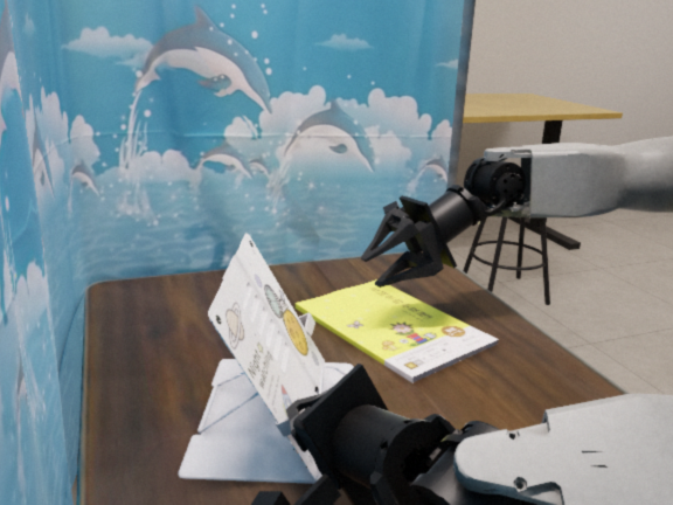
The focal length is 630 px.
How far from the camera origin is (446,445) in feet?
1.328

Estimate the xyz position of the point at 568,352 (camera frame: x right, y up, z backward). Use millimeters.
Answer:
(307, -132, -825)

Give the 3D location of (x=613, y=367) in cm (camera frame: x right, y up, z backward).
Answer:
(98.8, -41.0, -222.0)

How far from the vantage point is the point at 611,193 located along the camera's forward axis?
821 mm

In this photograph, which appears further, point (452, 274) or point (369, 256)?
point (452, 274)

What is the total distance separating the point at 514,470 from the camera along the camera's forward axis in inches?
13.79

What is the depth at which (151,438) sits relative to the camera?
2.085 ft

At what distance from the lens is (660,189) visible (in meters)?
0.812

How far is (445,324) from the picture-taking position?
34.47 inches

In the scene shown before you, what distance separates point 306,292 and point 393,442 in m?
0.559

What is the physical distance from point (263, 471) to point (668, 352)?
2190 millimetres

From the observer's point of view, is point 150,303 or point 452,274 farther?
point 452,274

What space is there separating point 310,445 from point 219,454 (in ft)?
0.532

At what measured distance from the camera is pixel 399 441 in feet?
1.398

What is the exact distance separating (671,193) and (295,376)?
54.6 cm

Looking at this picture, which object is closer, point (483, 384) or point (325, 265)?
point (483, 384)

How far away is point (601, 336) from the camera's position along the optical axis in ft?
8.002

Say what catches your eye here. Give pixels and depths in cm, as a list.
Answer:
- picture book [388, 333]: 84.3 cm
